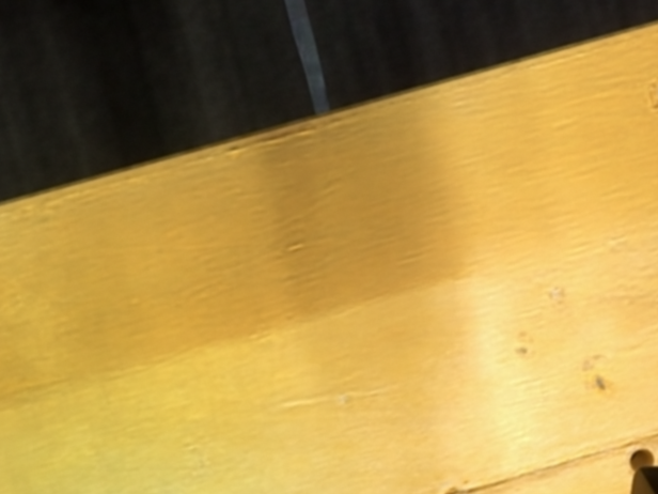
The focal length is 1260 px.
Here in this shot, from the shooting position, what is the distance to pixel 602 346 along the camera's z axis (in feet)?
1.50

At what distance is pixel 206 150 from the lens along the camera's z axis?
0.43m

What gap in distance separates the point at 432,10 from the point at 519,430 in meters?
0.91

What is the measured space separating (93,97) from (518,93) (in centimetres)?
87.7

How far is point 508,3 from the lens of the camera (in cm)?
131.8

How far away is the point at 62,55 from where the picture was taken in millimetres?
1251

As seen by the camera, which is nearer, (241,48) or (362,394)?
(362,394)

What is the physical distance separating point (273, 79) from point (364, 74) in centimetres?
9.4

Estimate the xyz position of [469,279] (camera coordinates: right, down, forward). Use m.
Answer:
(0.049, 0.011, 0.447)

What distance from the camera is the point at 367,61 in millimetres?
1301

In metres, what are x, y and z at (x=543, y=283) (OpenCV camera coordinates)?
(0.075, 0.013, 0.451)

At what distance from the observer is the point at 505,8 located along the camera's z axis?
51.88 inches

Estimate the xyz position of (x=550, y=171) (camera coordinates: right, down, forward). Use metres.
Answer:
(0.077, -0.026, 0.448)

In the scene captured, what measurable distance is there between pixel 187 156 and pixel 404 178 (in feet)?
0.25

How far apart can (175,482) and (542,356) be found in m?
0.14

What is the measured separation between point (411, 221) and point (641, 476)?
28.1 cm

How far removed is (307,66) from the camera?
1.29 meters

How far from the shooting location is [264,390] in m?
0.44

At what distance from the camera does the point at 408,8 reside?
1.30m
